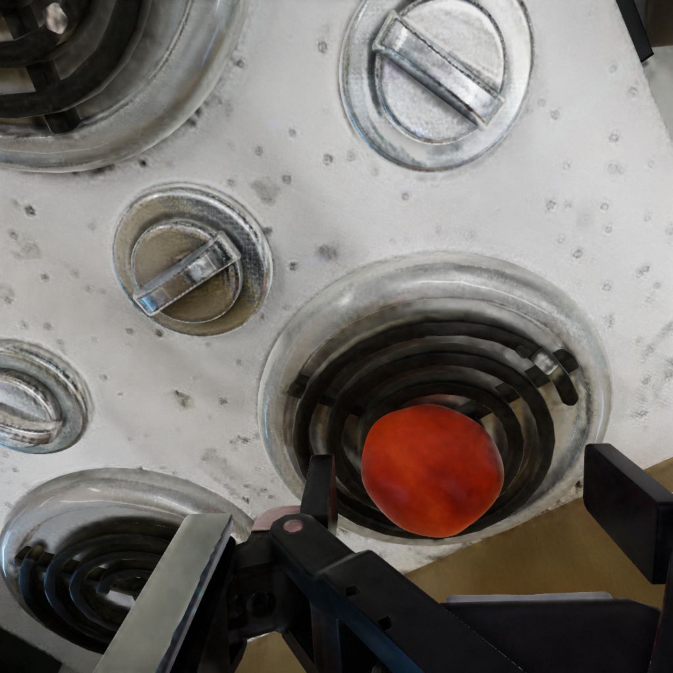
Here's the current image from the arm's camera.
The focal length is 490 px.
Find the real distance, not the image one, between the stove knob at (x=430, y=77) and the hob knob at (x=200, y=264). Round it. Reply in plain English.
Answer: About 8 cm apart.
depth from camera for the red fruit at (x=404, y=471)
Round it. Reply in plain English.
Answer: 14 cm from the camera.
distance from camera to the stove knob at (x=430, y=77)? Round it. Reply in plain English.
Answer: Depth: 12 cm.
the depth at point (x=476, y=397)? Round it. Reply in plain English.
Answer: It's 17 cm away.
How far into the scene is the hob knob at (x=200, y=264), counting from the camera? Round it. Reply in plain English.
Answer: Close to 15 cm.
